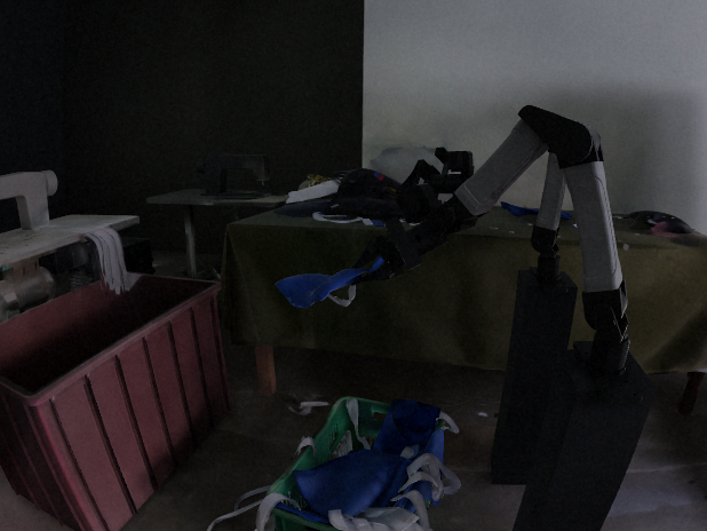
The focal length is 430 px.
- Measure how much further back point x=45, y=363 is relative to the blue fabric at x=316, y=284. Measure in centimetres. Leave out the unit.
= 38.2
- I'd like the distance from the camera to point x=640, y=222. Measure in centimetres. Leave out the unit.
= 149.7
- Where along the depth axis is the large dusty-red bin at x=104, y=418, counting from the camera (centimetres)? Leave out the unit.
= 98.4
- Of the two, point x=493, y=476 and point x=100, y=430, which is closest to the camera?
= point x=100, y=430
